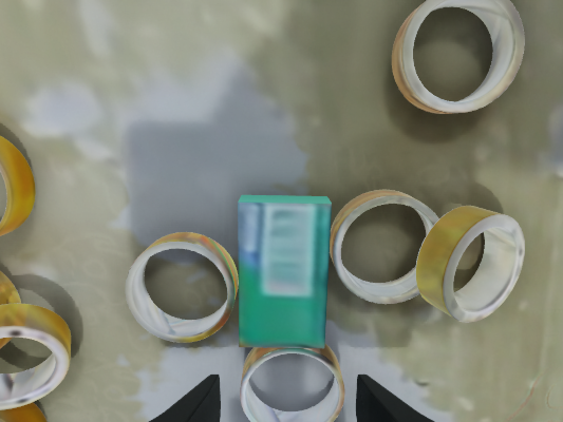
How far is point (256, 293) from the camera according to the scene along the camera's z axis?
12.5cm

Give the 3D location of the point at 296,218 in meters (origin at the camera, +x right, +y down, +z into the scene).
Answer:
(0.005, 0.003, 0.120)

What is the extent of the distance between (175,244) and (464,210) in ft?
0.299

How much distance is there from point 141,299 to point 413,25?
0.399 feet

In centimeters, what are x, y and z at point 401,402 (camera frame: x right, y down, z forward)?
(2.9, 4.7, 9.4)

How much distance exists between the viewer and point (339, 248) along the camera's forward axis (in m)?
0.123

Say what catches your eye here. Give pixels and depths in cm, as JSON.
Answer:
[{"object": "small teal box", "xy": [303, 235], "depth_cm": 12.1}]

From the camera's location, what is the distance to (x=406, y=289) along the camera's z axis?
129 mm

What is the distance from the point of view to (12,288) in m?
0.136

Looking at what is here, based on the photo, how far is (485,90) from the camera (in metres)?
0.116

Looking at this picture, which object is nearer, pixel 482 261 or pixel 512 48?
pixel 512 48

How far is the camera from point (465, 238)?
11.0 centimetres

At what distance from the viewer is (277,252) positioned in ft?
0.401

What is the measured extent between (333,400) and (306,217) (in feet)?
0.236

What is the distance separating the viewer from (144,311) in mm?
131

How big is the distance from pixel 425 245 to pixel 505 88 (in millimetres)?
51
